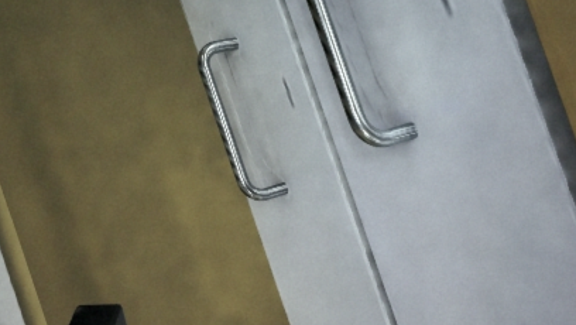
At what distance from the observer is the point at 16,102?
530 millimetres

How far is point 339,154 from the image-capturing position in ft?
1.107

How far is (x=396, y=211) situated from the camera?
305 millimetres

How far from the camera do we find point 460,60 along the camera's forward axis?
0.800 ft

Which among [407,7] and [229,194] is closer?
[407,7]

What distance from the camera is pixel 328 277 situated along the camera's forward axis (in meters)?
0.382

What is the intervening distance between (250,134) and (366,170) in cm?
13.2

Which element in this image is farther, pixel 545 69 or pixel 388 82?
pixel 388 82

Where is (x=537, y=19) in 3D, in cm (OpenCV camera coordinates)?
(8.3, -4.8, 20.3)

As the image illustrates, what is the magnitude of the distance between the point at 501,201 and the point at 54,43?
443 mm

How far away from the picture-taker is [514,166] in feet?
0.763

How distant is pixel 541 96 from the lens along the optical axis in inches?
8.58

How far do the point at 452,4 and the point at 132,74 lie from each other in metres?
0.395

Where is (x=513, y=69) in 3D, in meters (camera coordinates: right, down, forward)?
(0.083, -0.034, 0.223)

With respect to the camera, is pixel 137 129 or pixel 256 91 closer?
pixel 256 91

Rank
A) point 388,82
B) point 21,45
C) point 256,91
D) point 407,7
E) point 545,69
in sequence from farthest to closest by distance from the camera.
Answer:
point 21,45
point 256,91
point 388,82
point 407,7
point 545,69

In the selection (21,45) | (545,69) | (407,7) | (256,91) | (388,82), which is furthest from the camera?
(21,45)

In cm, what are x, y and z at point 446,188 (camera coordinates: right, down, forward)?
(7.1, 1.2, 26.9)

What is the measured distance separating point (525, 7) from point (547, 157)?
0.056 m

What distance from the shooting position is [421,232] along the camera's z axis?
29.2 cm

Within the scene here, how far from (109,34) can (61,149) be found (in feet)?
0.384

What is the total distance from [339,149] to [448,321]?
10.8cm

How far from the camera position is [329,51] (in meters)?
0.268
